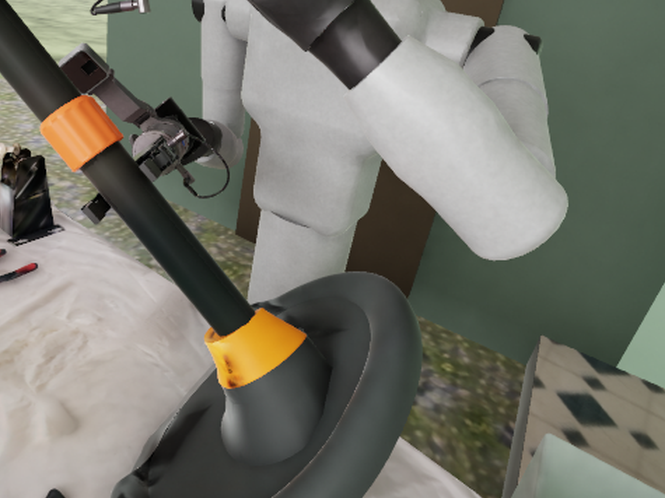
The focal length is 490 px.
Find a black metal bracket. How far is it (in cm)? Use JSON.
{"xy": [18, 176], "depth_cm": 96.0}
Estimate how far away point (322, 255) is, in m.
0.810
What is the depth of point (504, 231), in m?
0.378
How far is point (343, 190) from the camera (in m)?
0.743
